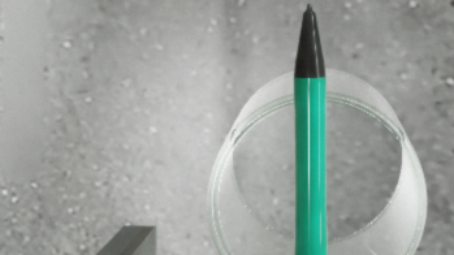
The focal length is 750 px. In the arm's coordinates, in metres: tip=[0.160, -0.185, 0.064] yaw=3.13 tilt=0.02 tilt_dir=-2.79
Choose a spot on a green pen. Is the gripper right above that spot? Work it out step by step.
Green pen: at (312, 63)
Going straight down, the gripper lands at: (336, 184)
Gap right in the image ≈ -0.008 m
Gap up in the image ≈ 0.043 m
Image right, in the arm's axes = (cos(yaw), sin(yaw)) = (cos(3.13), sin(3.13)) = (-1.000, 0.012)
Image up, in the arm's axes = (-sin(yaw), cos(yaw)) = (-0.012, -1.000)
Move = gap right × image right + gap up × image up = -0.008 × (-1.000, 0.012) + 0.043 × (-0.012, -1.000) = (0.007, -0.043) m
Goal = tip + move = (0.160, -0.185) + (0.007, -0.043) = (0.167, -0.228) m
Distance to move = √(0.007² + (-0.043)²) = 0.044 m
Lined up (within 0.02 m)? 0.044 ≥ 0.02, so no
